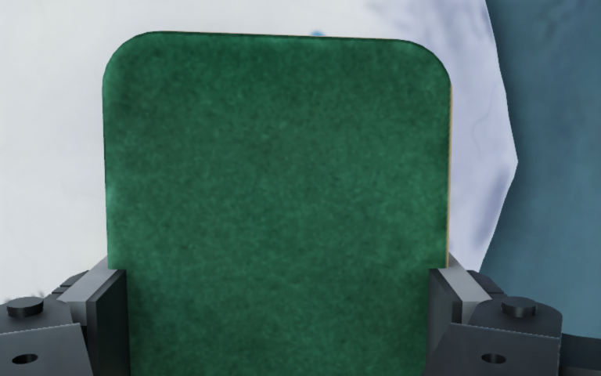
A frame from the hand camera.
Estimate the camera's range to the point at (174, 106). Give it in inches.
Around 4.5 in.

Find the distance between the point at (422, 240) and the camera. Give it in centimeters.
Roughly 11.9 cm.

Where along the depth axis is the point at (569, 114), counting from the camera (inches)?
Maybe 7.1 in.

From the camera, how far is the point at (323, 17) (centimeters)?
It's about 15.0 cm away.

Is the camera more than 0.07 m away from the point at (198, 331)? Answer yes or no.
Yes

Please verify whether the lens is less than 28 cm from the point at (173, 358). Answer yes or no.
Yes

